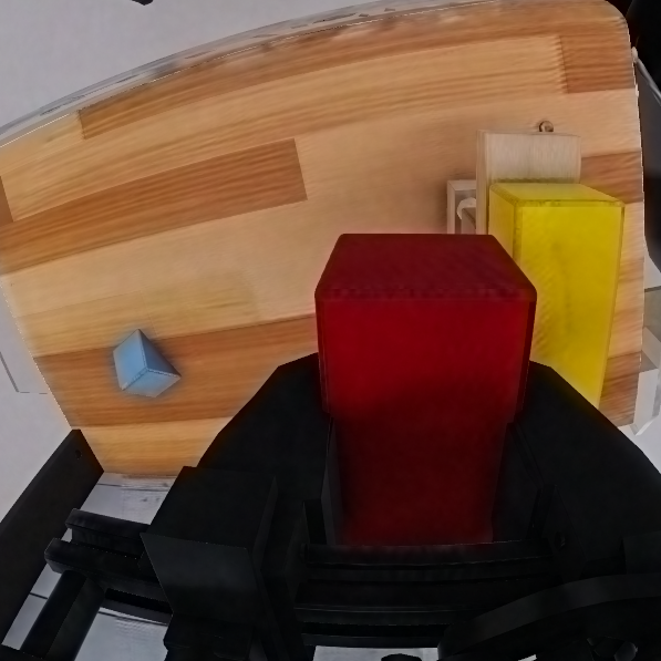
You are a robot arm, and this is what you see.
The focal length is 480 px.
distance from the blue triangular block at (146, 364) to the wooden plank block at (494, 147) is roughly 0.22 m
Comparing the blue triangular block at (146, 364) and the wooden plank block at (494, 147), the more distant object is the blue triangular block.
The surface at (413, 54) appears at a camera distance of 0.19 m.
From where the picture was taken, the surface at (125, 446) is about 0.32 m away.
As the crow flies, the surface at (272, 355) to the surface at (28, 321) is 0.18 m.
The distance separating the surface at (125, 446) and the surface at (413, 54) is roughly 0.31 m.
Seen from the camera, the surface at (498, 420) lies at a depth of 0.07 m.
